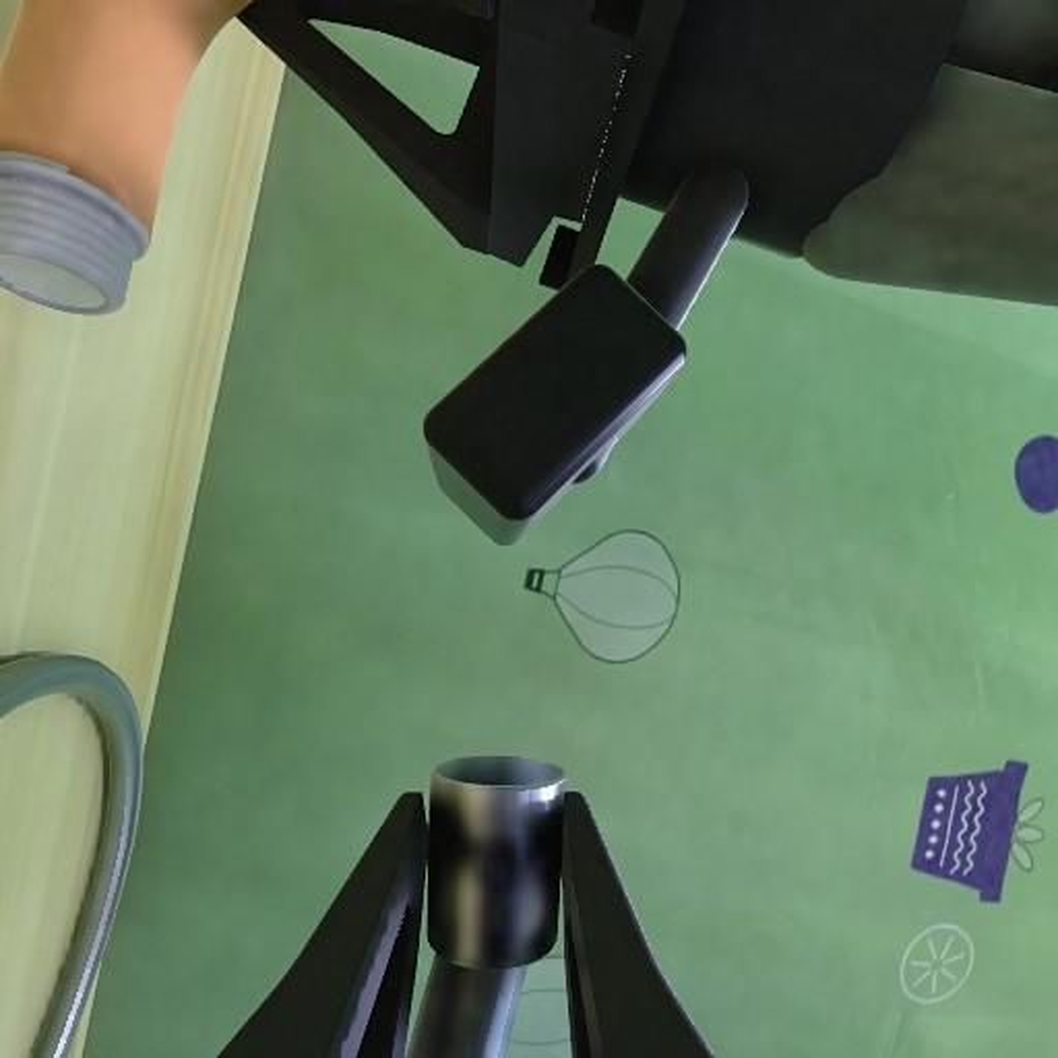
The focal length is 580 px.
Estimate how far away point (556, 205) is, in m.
0.135
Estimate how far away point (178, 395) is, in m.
0.300
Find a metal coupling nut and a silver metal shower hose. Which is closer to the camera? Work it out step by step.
Metal coupling nut: at (484, 920), depth ≈ 8.4 cm
Silver metal shower hose: at (42, 678), depth ≈ 20.0 cm
Depths: 8.4 < 20.0
Closer to the camera: metal coupling nut
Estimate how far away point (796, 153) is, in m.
0.109
